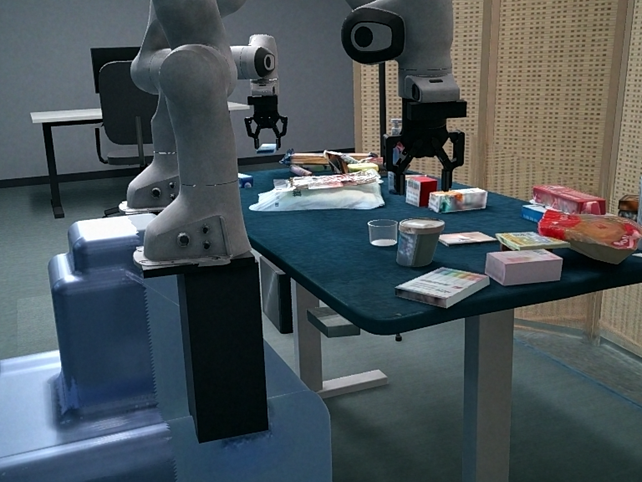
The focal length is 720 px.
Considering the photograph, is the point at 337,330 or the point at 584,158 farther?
the point at 584,158

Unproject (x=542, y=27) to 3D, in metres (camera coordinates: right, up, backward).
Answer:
(0.803, 0.775, -2.608)

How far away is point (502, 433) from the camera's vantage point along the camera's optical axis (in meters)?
1.418

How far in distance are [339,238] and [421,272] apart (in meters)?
0.290

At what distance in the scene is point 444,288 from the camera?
1115mm

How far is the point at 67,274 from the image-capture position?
1.470 metres

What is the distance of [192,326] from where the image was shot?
134.1 centimetres

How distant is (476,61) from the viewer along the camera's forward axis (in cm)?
276.7

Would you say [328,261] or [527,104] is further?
[527,104]

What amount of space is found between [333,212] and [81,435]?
750mm

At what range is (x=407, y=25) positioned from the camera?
1.124 metres

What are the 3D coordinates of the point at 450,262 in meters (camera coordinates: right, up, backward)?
(0.235, -0.039, -1.298)

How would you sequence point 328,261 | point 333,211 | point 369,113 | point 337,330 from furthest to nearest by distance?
1. point 369,113
2. point 333,211
3. point 328,261
4. point 337,330

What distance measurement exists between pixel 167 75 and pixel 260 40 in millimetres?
994

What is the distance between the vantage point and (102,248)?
1458 millimetres

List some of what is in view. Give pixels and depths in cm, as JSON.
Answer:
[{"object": "pink box", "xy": [524, 263], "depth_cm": 115.3}, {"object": "clear round cup", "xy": [384, 233], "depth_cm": 140.4}, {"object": "red food bag", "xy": [609, 246], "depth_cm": 117.2}]

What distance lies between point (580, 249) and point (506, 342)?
0.762 ft

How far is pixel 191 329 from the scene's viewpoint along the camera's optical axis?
4.401 feet
